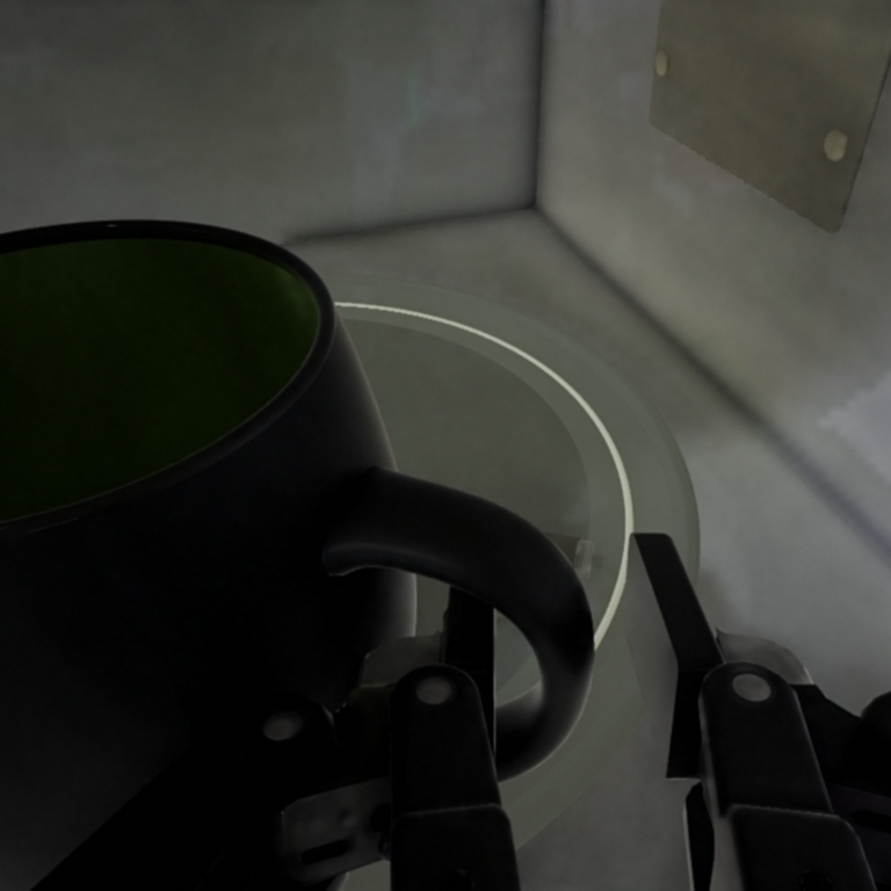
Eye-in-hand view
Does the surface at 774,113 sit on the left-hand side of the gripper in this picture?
Nope
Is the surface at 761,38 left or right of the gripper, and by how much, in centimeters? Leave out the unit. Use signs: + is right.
7.0
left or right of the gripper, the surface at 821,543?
right
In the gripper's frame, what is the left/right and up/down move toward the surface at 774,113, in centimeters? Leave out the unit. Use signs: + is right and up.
7.4, 7.4
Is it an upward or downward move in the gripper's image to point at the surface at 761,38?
up
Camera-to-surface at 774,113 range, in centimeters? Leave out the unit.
24.1
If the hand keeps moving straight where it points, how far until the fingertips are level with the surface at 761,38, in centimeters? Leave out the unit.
14.7
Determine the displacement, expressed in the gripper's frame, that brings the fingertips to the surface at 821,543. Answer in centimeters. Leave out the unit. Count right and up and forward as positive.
8.6, -4.3, 7.9
